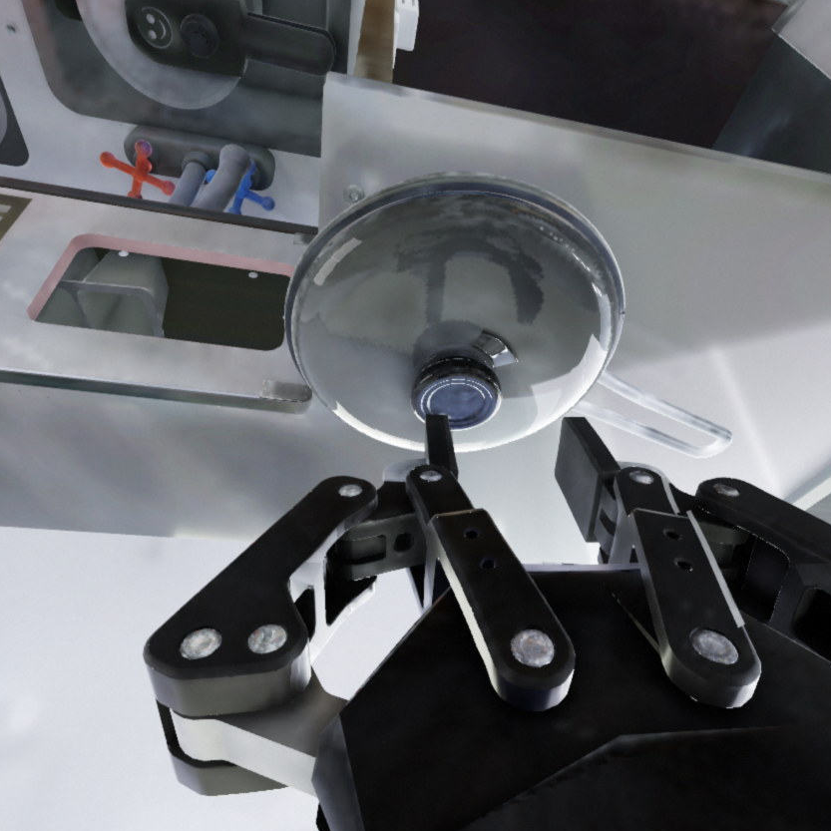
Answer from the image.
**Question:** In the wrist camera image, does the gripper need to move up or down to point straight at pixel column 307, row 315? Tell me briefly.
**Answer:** Shift up.

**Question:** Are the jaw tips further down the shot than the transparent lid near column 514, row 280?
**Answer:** Yes.

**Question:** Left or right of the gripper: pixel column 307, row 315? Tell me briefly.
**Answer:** From what I can see, left.

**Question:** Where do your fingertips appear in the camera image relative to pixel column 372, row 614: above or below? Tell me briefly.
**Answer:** The fingertips appear above pixel column 372, row 614 in the camera image.

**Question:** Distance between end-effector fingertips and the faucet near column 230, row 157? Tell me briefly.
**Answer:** It measures 37.1 cm.

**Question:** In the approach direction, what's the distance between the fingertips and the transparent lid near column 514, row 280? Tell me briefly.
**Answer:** About 1.5 cm, forward only.

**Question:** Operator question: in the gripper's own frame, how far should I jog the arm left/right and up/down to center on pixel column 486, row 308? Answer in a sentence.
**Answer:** The gripper should go 0.4 cm to the left and 3.7 cm up.

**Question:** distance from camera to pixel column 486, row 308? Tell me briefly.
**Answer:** 17.2 cm or so.

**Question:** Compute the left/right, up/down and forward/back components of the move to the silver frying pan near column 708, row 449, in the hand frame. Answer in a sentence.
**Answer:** Move the gripper 11.4 cm to the right, 4.1 cm down and 7.6 cm forward.

